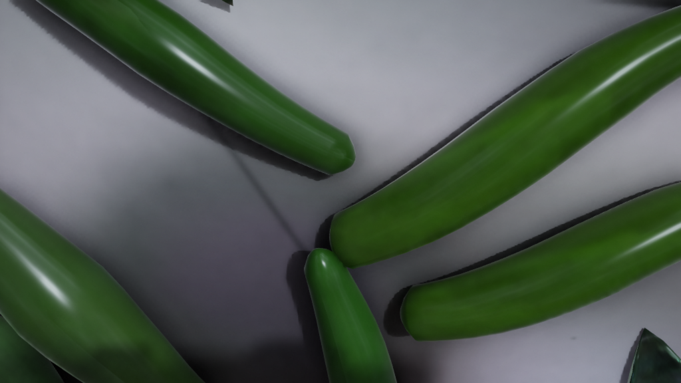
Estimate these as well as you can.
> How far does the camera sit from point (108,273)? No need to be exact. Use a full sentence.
From the look of it, point (108,273) is 0.15 meters from the camera.
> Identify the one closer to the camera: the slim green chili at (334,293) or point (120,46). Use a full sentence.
Between the slim green chili at (334,293) and point (120,46), the lens is nearest to point (120,46).
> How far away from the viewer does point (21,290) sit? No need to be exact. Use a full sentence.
From the lens, point (21,290) is about 0.13 meters away.
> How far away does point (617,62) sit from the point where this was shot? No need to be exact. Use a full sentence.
Looking through the camera, point (617,62) is about 0.12 meters away.
